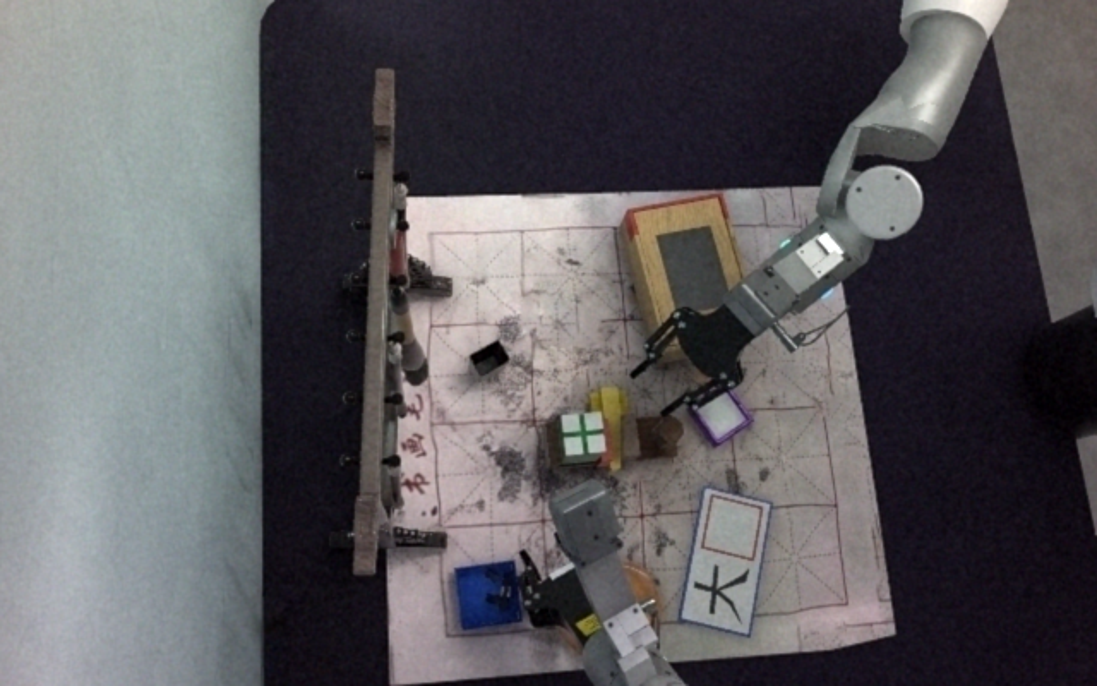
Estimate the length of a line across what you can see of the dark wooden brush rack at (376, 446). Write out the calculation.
True size ≈ 38.9 cm
Opposite edges: (388, 68), (388, 548)
Size in the image = 548 − 68 = 480 px
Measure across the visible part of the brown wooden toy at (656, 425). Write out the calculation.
True size ≈ 6.0 cm
Opposite edges: (620, 427), (682, 425)
Size in the image = √((682 − 620)² + (427 − 425)²) = 62 px
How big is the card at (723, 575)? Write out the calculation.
True size ≈ 13.6 cm
Opposite edges: (713, 629), (739, 494)
Size in the image = √((739 − 713)² + (629 − 494)²) = 137 px
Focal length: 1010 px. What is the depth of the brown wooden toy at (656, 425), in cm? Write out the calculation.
Depth = focal length × true size / size in the image = 1010 × 6.0 / 62 = 97.7 cm
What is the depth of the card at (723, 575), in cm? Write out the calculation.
Depth = focal length × true size / size in the image = 1010 × 13.6 / 137 = 100.3 cm
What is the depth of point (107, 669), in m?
0.500
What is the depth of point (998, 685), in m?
1.017
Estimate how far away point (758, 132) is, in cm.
114.7
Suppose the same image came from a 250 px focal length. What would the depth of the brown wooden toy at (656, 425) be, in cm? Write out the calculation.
Depth = focal length × true size / size in the image = 250 × 6.0 / 62 = 24.2 cm
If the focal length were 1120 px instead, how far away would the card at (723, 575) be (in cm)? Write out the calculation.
Depth = focal length × true size / size in the image = 1120 × 13.6 / 137 = 111.2 cm
